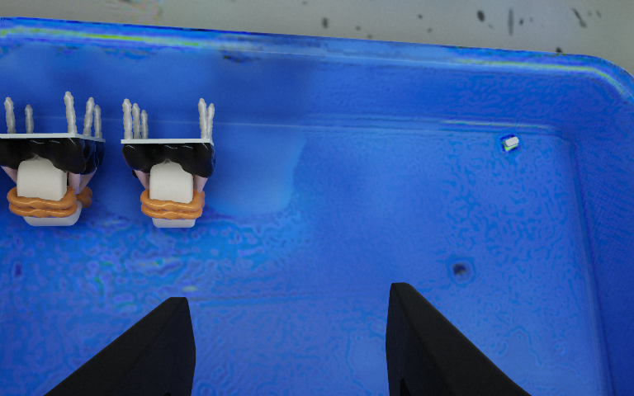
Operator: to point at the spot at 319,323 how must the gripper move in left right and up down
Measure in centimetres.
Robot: 0.6 cm to the right and 6.7 cm down to line up with the spot at 319,323.
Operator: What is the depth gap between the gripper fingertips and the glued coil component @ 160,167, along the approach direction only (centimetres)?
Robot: About 7.7 cm, forward only.
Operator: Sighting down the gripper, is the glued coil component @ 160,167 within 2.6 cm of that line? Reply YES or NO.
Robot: NO.
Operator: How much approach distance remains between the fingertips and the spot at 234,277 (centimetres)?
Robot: I'd say 7.5 cm.
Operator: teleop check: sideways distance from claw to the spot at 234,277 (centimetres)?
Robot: Estimate: 2.4 cm to the left.
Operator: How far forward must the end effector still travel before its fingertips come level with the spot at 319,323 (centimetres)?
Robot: Around 6.7 cm to go.
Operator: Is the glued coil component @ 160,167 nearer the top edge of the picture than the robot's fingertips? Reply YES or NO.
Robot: YES.
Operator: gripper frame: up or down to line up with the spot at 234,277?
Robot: In gripper coordinates, the vertical direction toward the spot at 234,277 is down.
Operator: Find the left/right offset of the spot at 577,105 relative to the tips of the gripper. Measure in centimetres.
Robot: Maybe 10.6 cm to the right.
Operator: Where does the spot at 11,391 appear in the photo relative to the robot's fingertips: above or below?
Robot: In the photo, the spot at 11,391 is below the robot's fingertips.
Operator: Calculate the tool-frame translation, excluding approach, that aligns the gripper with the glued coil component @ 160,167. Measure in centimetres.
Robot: The sideways and vertical offset from the gripper's axis to the glued coil component @ 160,167 is 4.3 cm to the left and 1.1 cm down.
